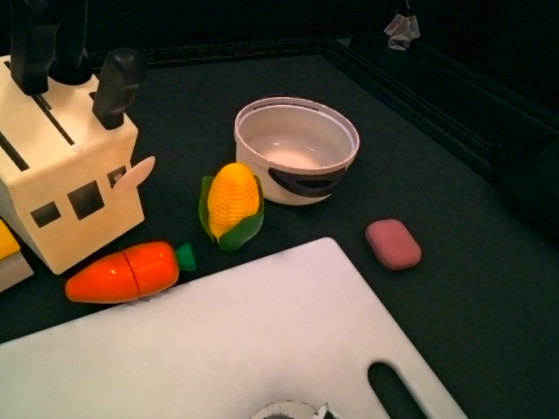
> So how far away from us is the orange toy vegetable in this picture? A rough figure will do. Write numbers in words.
Twenty centimetres
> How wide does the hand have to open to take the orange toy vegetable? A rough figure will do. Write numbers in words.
Three centimetres
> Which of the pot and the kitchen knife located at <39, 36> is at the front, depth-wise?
The kitchen knife
